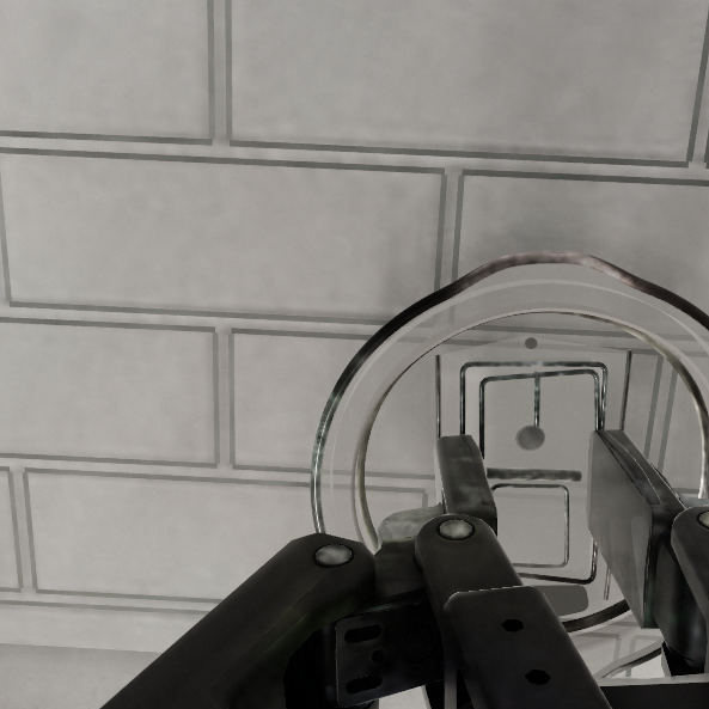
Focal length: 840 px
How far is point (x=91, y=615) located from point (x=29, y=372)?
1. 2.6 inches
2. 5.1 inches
1
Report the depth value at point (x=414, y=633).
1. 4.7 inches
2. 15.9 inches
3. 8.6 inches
1
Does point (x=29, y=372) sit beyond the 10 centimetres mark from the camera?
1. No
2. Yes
2
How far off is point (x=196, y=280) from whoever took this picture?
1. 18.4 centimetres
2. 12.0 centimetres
1
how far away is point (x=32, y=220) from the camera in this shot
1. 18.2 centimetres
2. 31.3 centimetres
1
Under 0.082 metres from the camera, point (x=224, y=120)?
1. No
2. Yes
1
